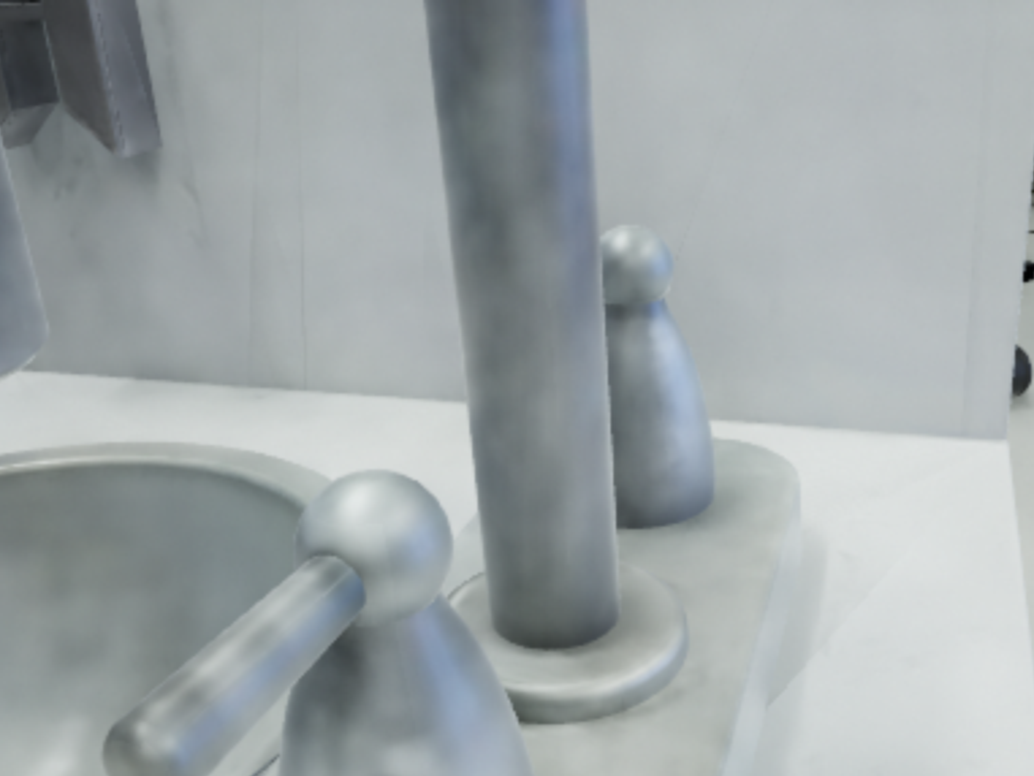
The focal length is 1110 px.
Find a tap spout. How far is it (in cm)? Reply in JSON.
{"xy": [525, 405], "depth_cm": 14.1}
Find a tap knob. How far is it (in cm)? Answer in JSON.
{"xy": [367, 644], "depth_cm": 10.3}
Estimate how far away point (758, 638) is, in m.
0.17
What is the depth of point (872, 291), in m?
0.26
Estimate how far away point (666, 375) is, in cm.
19.2
